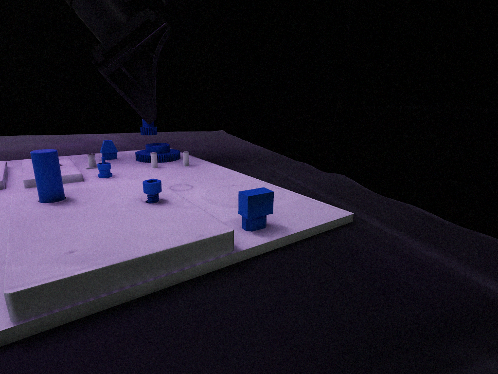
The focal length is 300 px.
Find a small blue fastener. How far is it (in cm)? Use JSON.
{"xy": [152, 185], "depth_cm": 21.2}
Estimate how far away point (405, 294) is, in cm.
15.2
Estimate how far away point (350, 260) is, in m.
0.18
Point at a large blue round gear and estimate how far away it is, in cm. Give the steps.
Pixel: (162, 157)
Edge pixels: (135, 153), (180, 153)
Span in the image = 180 - 135 = 45 px
Real span ~ 6.2 cm
Depth = focal length * real span / span in the image = 300 * 6.2 / 45 = 41.3 cm
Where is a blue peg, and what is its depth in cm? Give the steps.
Pixel: (46, 183)
Edge pixels: (43, 149), (52, 202)
Span in the image = sqrt((52 - 43)**2 + (202 - 149)**2) = 54 px
Real span ~ 3.7 cm
Depth = focal length * real span / span in the image = 300 * 3.7 / 54 = 20.6 cm
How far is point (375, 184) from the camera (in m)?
0.81
